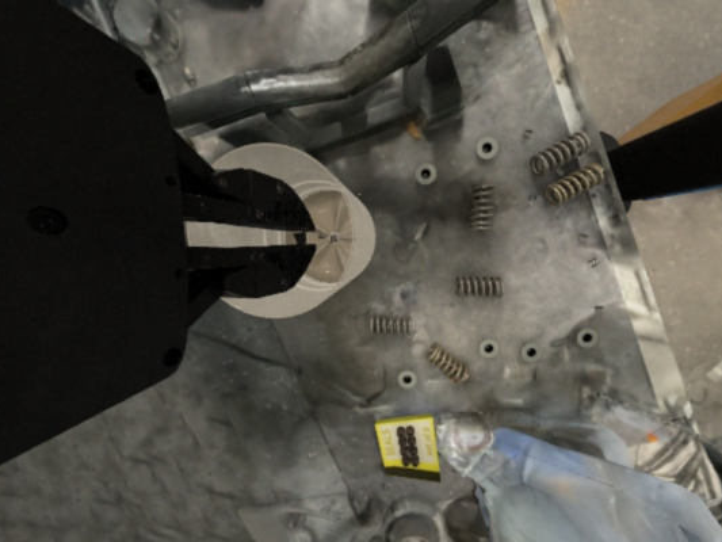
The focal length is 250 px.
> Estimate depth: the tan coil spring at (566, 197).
Approx. 25.5 cm.
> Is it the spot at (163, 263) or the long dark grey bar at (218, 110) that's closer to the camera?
The spot at (163, 263).
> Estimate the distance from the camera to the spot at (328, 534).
Approx. 36.9 cm.
